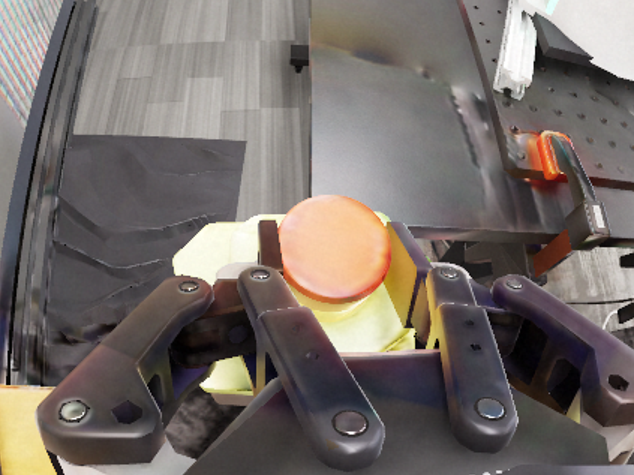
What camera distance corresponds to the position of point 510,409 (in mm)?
78

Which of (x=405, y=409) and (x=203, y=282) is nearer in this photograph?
(x=405, y=409)

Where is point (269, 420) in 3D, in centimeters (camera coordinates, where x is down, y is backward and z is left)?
(3.3, -8.2, 0.8)

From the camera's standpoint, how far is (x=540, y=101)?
0.368 m

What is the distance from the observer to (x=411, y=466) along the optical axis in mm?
73

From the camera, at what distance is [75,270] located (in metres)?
1.212

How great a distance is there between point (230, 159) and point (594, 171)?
1.169m

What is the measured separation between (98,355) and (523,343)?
0.114 meters

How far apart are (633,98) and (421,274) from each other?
1.323 ft

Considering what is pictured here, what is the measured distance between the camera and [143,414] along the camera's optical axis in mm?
76

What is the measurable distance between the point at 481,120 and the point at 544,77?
0.087 m

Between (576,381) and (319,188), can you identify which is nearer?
(576,381)

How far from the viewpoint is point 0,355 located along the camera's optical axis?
0.977 metres

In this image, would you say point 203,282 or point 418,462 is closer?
point 418,462

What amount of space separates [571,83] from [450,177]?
174mm

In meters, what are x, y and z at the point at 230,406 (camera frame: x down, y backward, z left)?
(0.103, -0.275, 0.051)

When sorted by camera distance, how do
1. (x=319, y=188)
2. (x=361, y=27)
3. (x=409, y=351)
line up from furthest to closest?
(x=361, y=27) → (x=319, y=188) → (x=409, y=351)

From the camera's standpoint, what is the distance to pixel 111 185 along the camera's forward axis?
1334 mm

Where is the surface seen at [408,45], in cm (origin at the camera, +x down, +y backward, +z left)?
(-16.9, -39.8, -8.3)

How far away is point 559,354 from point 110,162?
4.776 feet

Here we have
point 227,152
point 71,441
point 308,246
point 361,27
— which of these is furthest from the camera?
point 227,152

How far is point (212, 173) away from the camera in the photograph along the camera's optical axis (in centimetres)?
134.7

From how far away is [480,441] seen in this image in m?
0.074
